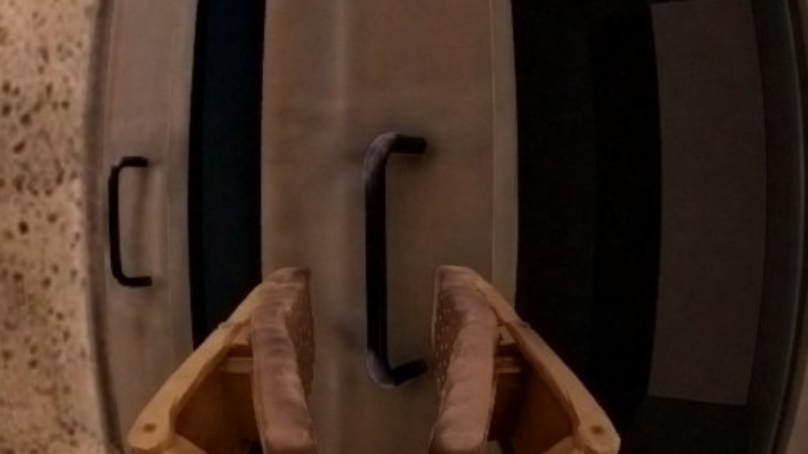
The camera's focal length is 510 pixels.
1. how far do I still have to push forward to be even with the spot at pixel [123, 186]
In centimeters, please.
22.9 cm
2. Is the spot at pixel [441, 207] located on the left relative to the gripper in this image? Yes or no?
No
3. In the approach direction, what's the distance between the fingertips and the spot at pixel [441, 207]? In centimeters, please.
3.9 cm
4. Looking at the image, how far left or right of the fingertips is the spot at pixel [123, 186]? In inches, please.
Left by 8.3 in
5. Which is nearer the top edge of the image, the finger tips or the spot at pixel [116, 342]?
The finger tips
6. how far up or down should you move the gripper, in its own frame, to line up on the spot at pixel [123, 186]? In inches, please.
Down by 1.6 in
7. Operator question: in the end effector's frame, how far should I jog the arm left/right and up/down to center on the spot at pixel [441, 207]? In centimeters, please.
Right by 2.6 cm, up by 1.5 cm
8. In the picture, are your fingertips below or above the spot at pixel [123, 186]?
Below
